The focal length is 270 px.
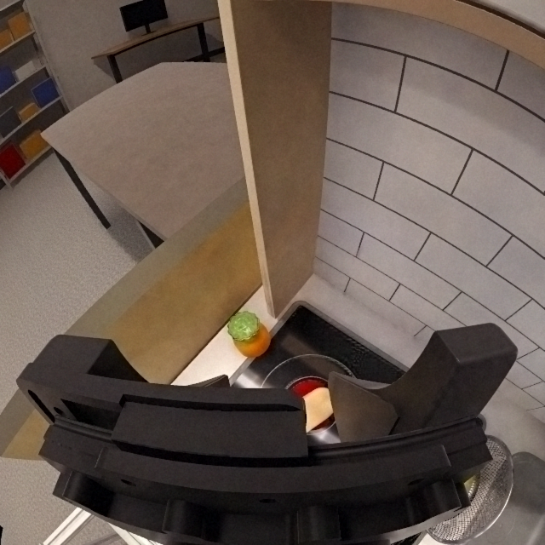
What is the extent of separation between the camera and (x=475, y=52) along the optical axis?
7.3cm

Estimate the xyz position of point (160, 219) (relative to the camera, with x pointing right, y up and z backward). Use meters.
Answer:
(-0.176, 0.084, -0.402)

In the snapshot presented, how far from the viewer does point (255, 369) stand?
0.891 feet

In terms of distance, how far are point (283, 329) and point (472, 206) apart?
21.8cm

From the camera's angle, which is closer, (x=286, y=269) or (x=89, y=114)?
(x=286, y=269)

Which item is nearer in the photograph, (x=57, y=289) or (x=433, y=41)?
(x=433, y=41)

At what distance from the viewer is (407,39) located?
91 mm

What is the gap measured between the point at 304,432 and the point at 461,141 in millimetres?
159

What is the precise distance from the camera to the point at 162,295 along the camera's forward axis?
0.193 metres

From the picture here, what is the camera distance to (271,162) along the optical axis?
0.144m

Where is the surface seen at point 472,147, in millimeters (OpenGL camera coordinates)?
(109, 68, -112)

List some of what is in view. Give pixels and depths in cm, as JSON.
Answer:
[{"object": "mesh basket", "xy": [473, 490], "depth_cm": 16.9}]

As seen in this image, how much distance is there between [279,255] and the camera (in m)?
0.220

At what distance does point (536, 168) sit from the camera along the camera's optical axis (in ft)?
0.290

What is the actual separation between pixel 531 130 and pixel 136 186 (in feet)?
1.797

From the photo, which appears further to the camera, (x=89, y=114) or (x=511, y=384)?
(x=89, y=114)

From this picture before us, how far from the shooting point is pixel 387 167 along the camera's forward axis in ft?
0.533

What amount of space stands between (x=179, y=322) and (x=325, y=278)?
0.178 meters
